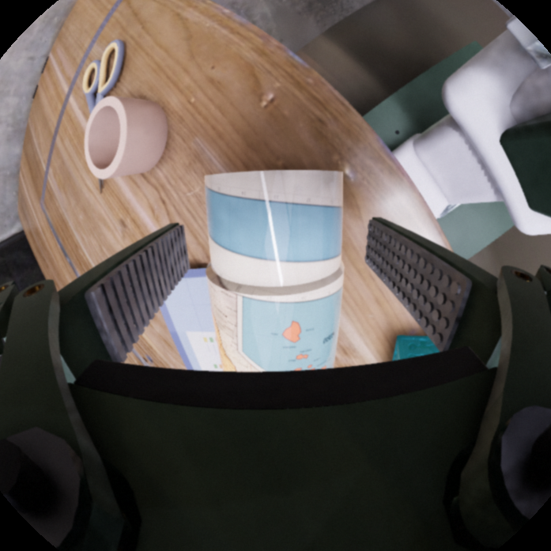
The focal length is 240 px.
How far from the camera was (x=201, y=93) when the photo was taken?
16.2 centimetres

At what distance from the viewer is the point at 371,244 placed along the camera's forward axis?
10.5 cm

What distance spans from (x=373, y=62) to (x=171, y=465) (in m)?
1.170

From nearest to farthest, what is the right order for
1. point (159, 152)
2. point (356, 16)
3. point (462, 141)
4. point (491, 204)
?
point (159, 152) < point (462, 141) < point (491, 204) < point (356, 16)

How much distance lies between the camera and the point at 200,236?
22.2 centimetres

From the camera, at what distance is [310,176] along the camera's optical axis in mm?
102

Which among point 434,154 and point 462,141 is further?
point 434,154

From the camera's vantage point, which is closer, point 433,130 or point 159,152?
point 159,152

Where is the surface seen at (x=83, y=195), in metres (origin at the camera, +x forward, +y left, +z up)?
(0.267, 0.286, 0.118)

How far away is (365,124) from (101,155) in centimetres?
24.2

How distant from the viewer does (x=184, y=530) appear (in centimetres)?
0.9

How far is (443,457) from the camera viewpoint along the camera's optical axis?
1.3 cm

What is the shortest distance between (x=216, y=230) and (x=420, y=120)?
0.707 metres

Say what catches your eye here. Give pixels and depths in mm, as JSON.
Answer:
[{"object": "scissors", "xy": [88, 92], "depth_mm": 180}, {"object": "pink tape roll", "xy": [122, 133], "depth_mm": 145}]

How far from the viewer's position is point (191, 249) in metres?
0.232

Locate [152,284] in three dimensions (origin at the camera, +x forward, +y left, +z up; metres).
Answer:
(0.074, 0.041, -0.003)

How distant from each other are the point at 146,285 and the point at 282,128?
0.489 feet

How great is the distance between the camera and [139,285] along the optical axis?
6.7cm
